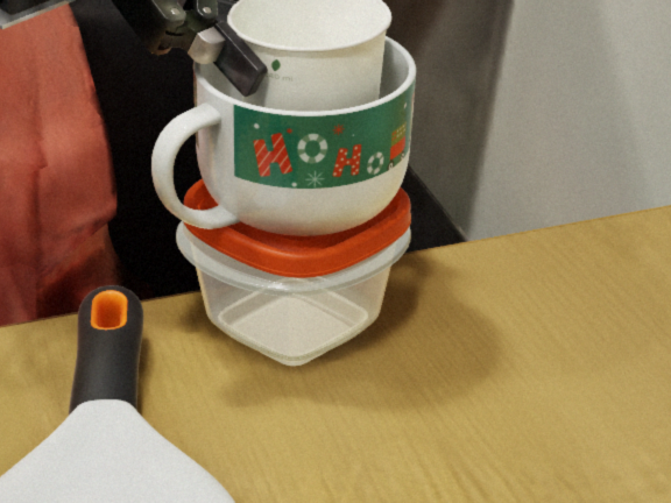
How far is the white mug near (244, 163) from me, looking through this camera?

40.0 inches

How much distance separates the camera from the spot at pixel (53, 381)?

42.6 inches

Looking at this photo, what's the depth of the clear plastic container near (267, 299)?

41.6 inches

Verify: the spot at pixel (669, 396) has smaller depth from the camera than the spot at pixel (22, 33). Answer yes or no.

yes

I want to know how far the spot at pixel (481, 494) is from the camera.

39.1 inches

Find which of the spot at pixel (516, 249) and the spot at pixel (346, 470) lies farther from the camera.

the spot at pixel (516, 249)

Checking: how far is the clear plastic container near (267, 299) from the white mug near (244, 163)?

3.3 inches

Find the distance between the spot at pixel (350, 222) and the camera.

41.0 inches

